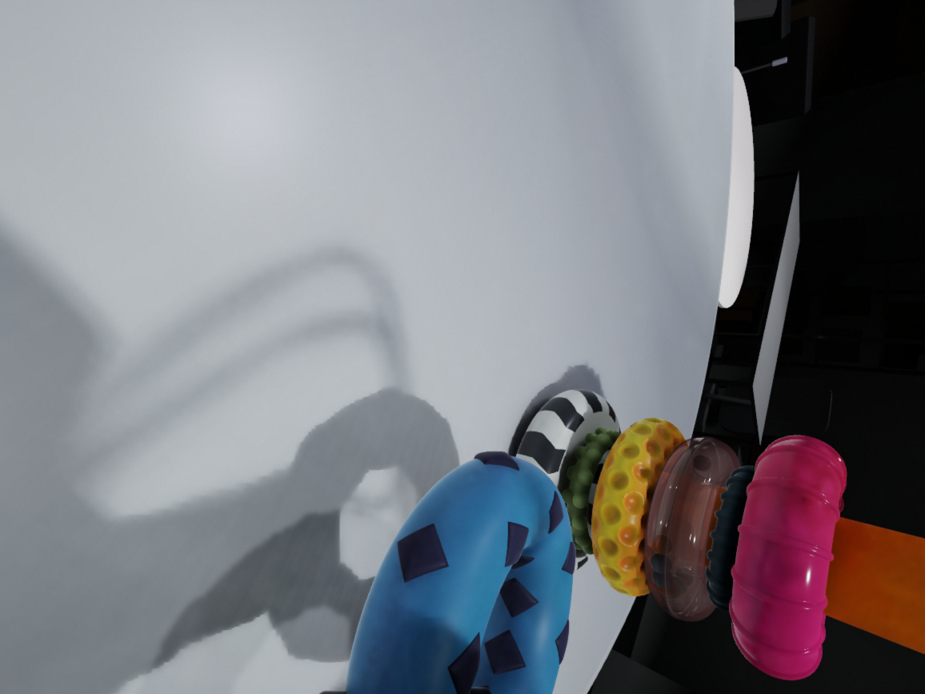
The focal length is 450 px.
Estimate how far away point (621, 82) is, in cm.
30.8
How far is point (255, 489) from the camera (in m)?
0.136
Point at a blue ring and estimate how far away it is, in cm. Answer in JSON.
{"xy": [424, 603], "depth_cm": 9.1}
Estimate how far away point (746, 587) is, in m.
0.161
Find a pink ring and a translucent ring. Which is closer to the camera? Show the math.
Pink ring: at (763, 617), depth ≈ 15.8 cm
Translucent ring: at (682, 511), depth ≈ 18.4 cm
Compare the depths: 15.8 < 18.4
Answer: pink ring
